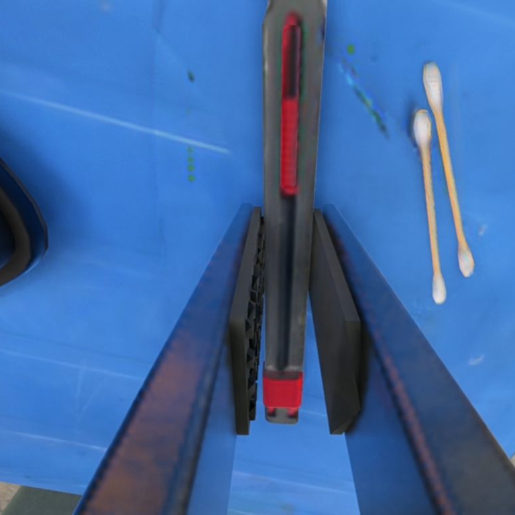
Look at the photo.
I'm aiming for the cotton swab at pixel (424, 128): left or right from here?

right

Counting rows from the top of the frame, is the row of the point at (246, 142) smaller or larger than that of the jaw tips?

Smaller.

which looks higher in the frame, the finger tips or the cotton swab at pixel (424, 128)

The cotton swab at pixel (424, 128).

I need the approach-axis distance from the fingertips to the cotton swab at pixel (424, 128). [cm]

1.7 cm.

